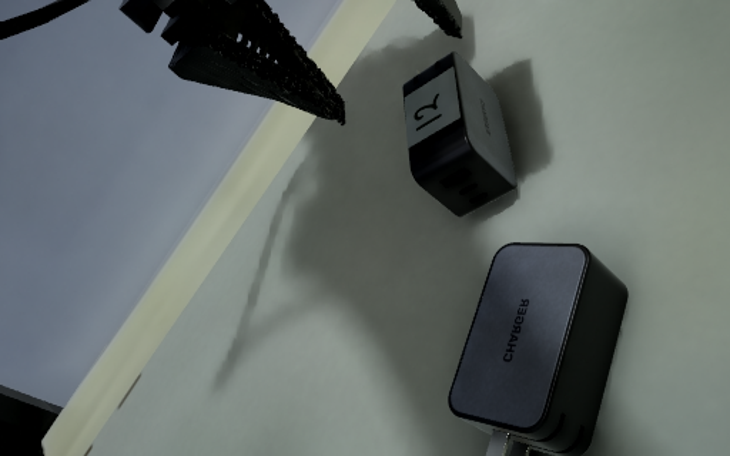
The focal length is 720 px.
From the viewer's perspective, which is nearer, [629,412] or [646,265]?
[629,412]

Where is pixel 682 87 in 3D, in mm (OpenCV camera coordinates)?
(124, -55, 283)

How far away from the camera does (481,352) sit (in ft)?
0.813

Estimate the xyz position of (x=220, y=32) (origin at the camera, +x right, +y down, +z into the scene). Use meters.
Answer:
(-0.056, -0.076, 0.281)

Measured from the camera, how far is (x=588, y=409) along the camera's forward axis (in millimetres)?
235

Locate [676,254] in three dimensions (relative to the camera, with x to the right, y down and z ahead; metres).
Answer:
(0.108, 0.009, 0.250)

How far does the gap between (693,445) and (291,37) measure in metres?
0.227

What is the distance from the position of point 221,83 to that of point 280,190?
16.9 centimetres

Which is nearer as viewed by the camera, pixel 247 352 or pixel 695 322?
pixel 695 322

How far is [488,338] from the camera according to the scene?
24.9 cm

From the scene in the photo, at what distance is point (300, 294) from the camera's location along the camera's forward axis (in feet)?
1.270

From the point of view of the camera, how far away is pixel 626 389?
0.783 ft

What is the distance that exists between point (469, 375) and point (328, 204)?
0.185 m

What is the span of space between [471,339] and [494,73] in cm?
16.6

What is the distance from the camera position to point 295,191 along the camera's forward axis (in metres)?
0.441

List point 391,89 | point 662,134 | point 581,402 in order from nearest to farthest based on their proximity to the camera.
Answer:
1. point 581,402
2. point 662,134
3. point 391,89

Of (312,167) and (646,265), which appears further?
(312,167)

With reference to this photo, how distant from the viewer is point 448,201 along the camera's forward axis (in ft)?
1.034

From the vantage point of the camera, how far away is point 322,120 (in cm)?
46.1

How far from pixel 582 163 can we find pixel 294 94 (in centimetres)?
12.3

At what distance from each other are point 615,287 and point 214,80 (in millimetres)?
170

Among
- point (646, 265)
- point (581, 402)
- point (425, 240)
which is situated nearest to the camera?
point (581, 402)

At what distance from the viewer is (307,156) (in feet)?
1.485
